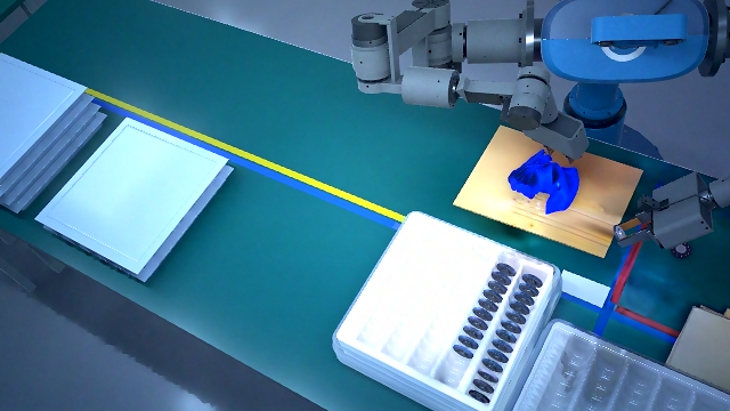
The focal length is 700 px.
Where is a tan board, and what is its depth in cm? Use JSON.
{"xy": [594, 228], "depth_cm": 151.0}
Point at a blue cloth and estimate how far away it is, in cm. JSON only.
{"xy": [567, 187], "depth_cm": 154.3}
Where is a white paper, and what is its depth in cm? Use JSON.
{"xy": [581, 284], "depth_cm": 144.5}
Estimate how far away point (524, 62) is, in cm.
145.7
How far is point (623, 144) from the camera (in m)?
2.217
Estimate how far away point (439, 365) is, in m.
1.292
